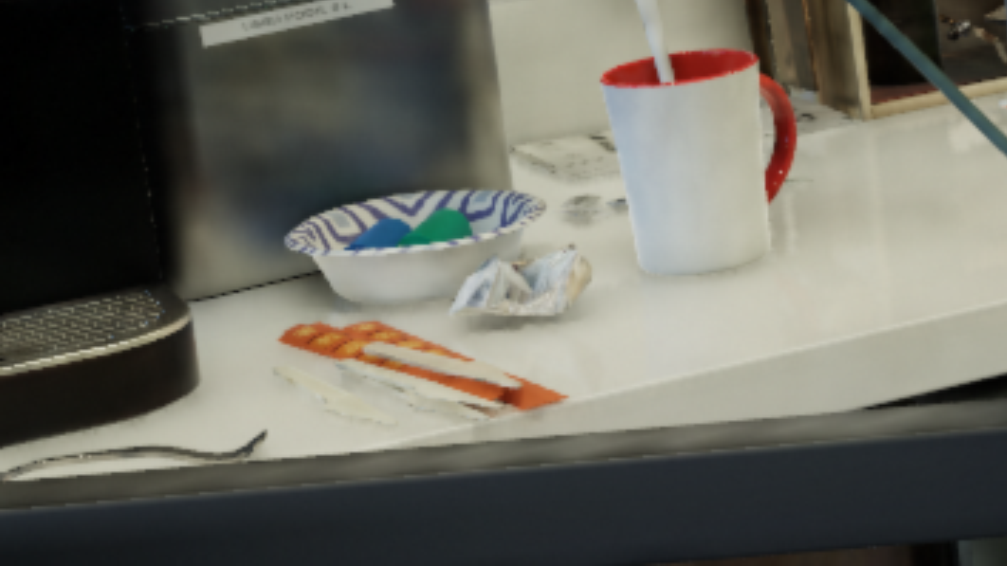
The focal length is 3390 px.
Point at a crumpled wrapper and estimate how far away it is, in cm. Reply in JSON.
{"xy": [504, 294], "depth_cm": 182.2}
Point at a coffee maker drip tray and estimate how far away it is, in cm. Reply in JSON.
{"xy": [146, 374], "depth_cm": 173.2}
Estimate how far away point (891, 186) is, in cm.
205.1
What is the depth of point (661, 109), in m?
1.866
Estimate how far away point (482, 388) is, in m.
1.688
